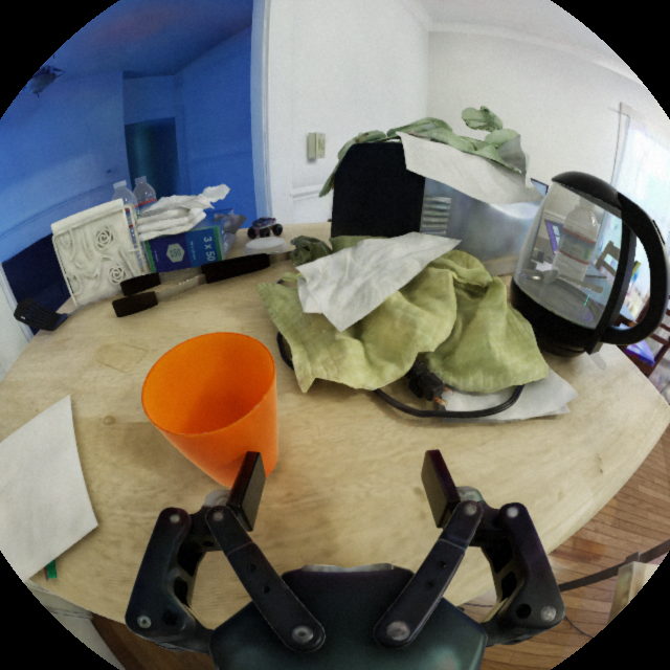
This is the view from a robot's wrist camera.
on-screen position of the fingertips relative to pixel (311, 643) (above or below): above
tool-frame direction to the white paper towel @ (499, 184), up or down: up
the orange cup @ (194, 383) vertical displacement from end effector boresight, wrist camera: up by 22 millimetres
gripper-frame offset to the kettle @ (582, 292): right by 262 millimetres, up by 83 millimetres and forward by 97 millimetres
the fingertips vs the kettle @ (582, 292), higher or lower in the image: lower
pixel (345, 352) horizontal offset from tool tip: right by 5 millimetres
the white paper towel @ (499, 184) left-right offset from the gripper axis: right by 189 millimetres
